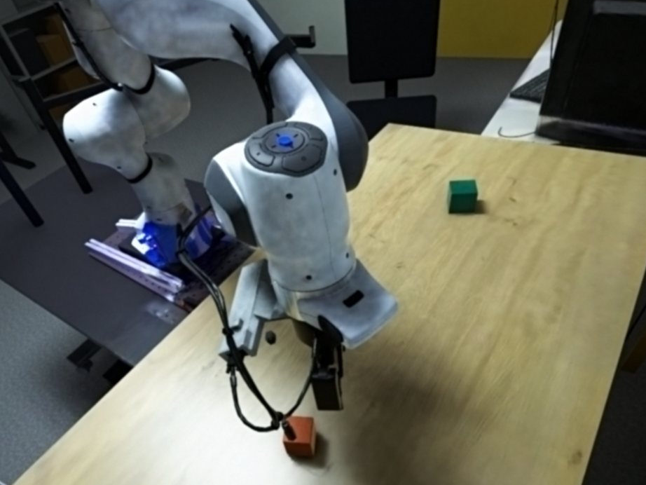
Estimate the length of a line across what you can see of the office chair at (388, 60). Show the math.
True span ≈ 43.5 cm
Opposite edges: (348, 61), (435, 60)
Span in pixels = √((435 − 348)² + (61 − 60)²) = 87 px
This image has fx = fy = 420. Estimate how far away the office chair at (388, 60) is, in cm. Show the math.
Distance from the camera = focal length × true span ÷ span in pixels = 420 × 43.5 ÷ 87 = 210.0 cm
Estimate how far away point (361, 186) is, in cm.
102.9
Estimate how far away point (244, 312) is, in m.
0.465
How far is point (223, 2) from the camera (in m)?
0.425
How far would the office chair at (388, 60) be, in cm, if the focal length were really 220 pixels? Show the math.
Distance from the camera = focal length × true span ÷ span in pixels = 220 × 43.5 ÷ 87 = 110.0 cm
